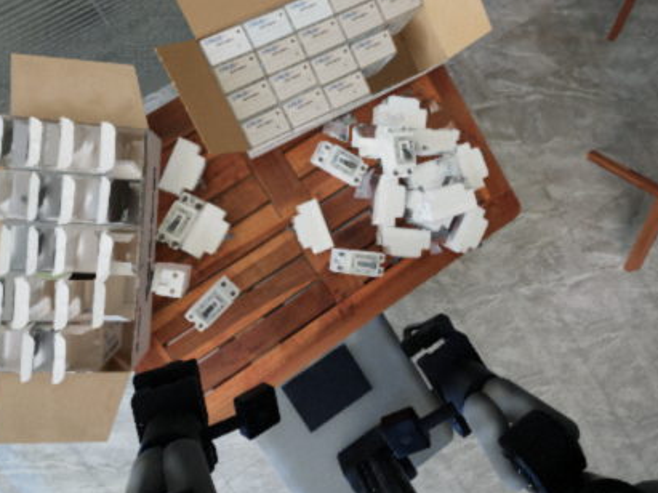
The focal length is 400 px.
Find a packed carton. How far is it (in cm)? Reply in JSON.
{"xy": [255, 132], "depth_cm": 54.9}
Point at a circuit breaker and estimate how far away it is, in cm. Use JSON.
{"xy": [160, 276], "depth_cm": 54.6}
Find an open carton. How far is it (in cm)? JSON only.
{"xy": [61, 306], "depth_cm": 48.2}
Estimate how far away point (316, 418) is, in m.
1.06
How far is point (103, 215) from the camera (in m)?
0.49
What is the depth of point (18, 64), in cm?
48.4
